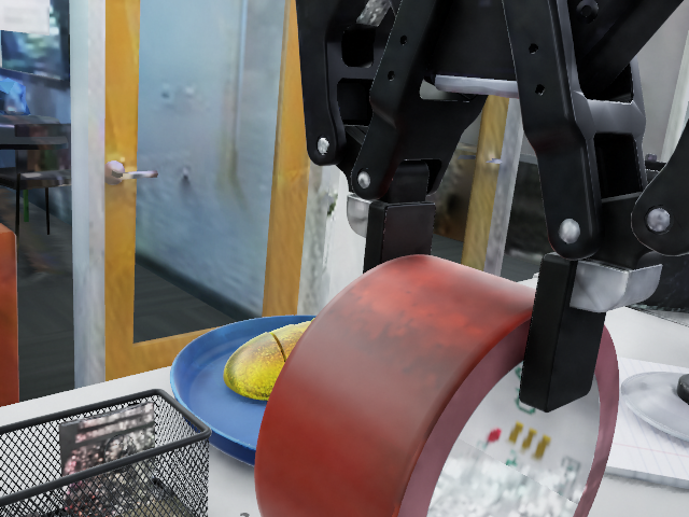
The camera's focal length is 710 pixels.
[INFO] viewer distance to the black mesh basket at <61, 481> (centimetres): 31.1
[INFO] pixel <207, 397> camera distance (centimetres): 51.8
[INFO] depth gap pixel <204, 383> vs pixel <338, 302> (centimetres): 35.4
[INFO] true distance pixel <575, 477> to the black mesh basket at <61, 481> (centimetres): 21.9
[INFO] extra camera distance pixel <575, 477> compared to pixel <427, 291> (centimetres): 3.3
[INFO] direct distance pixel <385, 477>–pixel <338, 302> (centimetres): 5.0
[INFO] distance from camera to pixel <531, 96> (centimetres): 14.9
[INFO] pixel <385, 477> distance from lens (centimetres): 15.1
